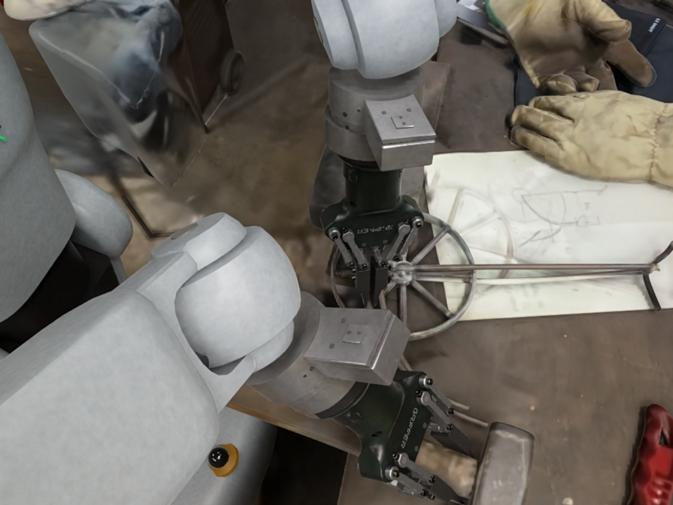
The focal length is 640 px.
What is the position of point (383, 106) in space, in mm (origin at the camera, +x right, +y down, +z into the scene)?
(34, -106, 461)

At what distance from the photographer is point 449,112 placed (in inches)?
33.46

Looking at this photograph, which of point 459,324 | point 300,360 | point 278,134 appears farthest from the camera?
point 278,134

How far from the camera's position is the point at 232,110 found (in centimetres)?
210.4

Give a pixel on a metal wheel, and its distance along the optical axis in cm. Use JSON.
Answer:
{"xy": [403, 273], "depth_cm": 69.9}

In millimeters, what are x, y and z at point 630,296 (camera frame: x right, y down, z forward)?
(321, 48, 693)

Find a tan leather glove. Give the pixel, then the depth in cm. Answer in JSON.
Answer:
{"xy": [595, 148], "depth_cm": 74.5}

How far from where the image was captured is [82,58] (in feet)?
5.487

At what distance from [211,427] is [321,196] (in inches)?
19.20

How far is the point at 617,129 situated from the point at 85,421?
0.667 metres

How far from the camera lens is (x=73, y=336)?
11.46 inches

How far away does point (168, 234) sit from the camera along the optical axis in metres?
1.851

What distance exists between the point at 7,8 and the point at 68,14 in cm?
14.7

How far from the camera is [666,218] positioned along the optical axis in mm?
744

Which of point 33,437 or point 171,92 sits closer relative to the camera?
point 33,437

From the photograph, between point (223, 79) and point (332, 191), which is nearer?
point (332, 191)

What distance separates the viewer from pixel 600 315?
686 millimetres

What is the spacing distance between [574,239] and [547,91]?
8.27 inches

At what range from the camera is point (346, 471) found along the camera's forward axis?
2.004 ft
